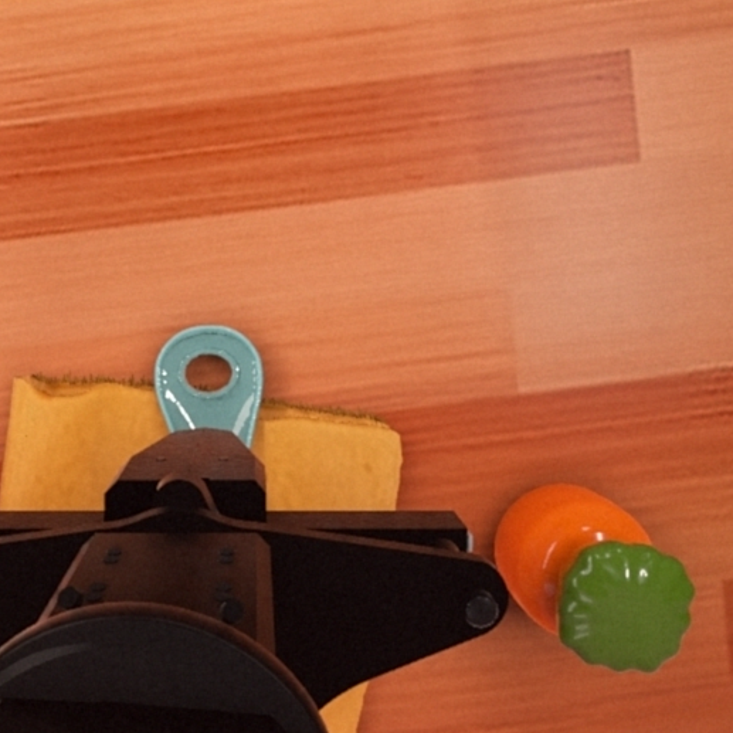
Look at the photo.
width across the toy vegetable:
3.7 centimetres.
measured depth of the teal brush:
22.2 centimetres.
